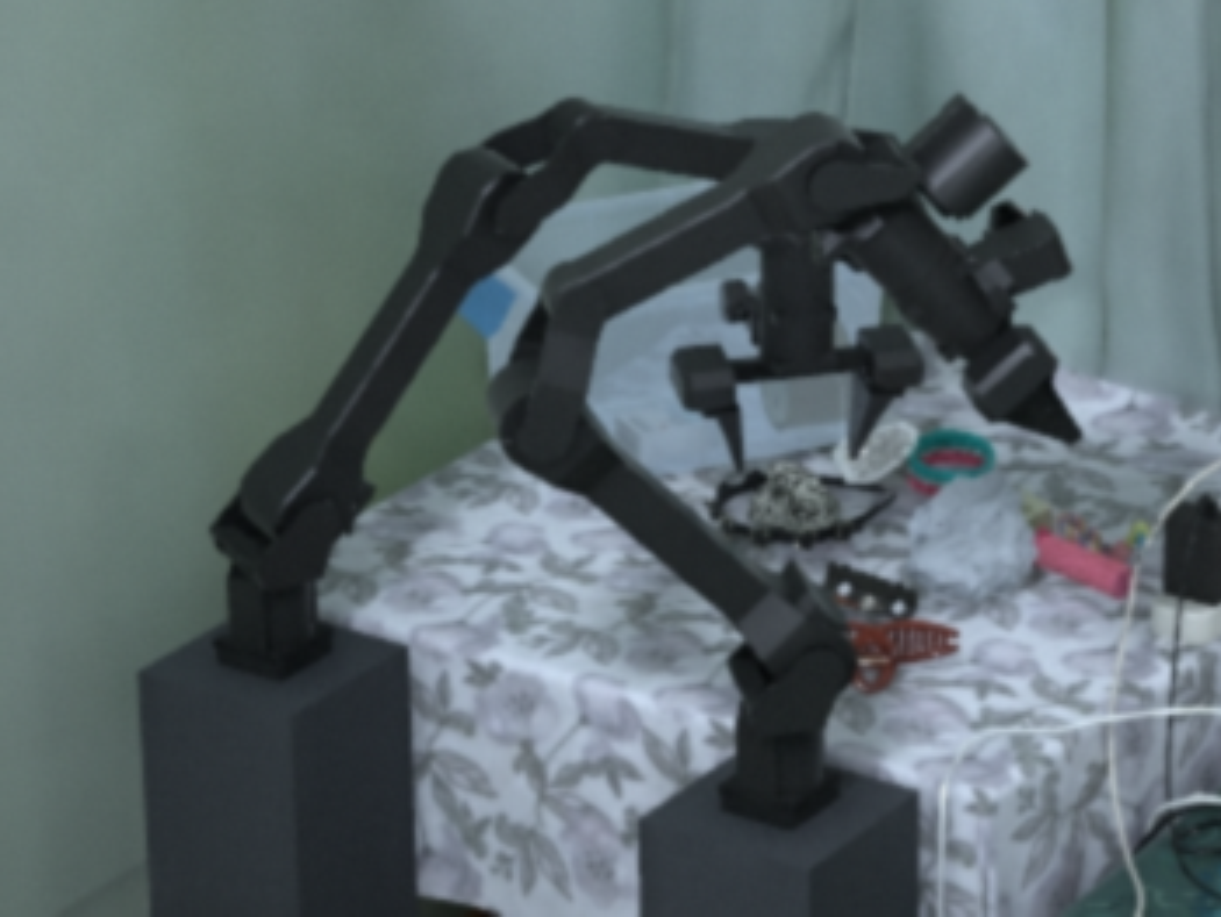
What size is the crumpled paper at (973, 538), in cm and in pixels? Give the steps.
Actual size ~ 10.7 cm
Opposite edges: (925, 588), (1021, 491)
Size in pixels = sqrt((1021 - 925)**2 + (588 - 491)**2) = 136 px
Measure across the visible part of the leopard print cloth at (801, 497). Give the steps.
Actual size ~ 6.5 cm
Opposite edges: (757, 489), (840, 505)
Size in pixels = sqrt((840 - 757)**2 + (505 - 489)**2) = 85 px
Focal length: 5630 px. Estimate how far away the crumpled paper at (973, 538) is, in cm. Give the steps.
Distance = focal length * actual size / size in pixels = 5630 * 10.7 / 136 = 442.9 cm
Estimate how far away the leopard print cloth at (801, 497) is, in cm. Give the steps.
Distance = focal length * actual size / size in pixels = 5630 * 6.5 / 85 = 430.5 cm
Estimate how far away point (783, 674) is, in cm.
379.3
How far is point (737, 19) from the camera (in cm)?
455.3
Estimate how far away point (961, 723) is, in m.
3.987
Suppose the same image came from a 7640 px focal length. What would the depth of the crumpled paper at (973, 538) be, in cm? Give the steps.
Distance = focal length * actual size / size in pixels = 7640 * 10.7 / 136 = 601.1 cm
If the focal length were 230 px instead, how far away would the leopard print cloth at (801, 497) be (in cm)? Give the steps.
Distance = focal length * actual size / size in pixels = 230 * 6.5 / 85 = 17.6 cm
